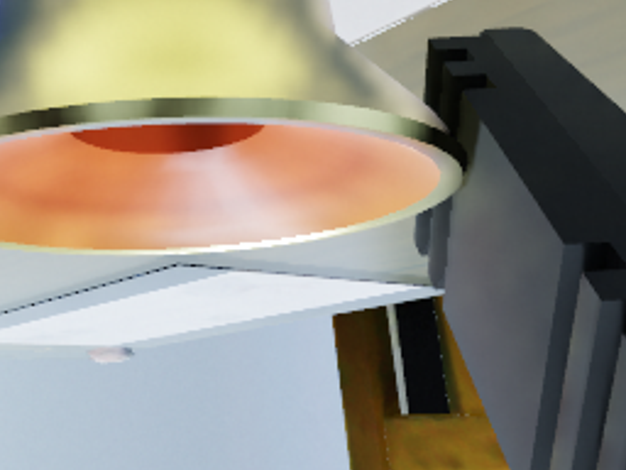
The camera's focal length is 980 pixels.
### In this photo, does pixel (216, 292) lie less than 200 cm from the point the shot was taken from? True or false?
true

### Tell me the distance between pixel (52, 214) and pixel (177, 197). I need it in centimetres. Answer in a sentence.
They're about 0.9 cm apart.

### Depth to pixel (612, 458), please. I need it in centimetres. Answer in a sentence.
It's about 4.3 cm away.

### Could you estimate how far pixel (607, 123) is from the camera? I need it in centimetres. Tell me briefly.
Roughly 5.6 cm.

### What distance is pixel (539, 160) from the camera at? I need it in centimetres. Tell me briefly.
5.2 cm from the camera.

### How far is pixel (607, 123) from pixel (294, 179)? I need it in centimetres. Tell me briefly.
Close to 2.1 cm.

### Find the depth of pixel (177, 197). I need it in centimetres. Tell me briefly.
About 7.0 cm.

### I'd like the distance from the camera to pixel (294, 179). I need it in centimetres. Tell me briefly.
Close to 6.7 cm.

